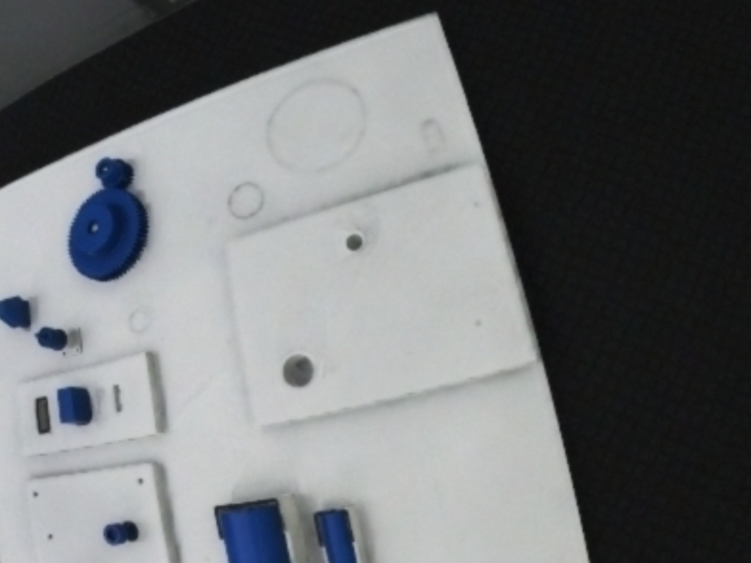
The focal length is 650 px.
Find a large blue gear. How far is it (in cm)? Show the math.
Location: (127, 215)
Endpoints: (89, 277), (126, 191)
Span in the image = √((126 - 89)² + (277 - 191)²) = 94 px
Actual span ≈ 6.0 cm
Distance = focal length × actual span / span in the image = 650 × 6.0 / 94 = 41.5 cm
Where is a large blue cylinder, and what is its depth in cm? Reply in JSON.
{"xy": [253, 560], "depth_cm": 29.1}
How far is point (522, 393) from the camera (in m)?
0.307
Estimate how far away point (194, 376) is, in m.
0.362
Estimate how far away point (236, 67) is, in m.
0.419
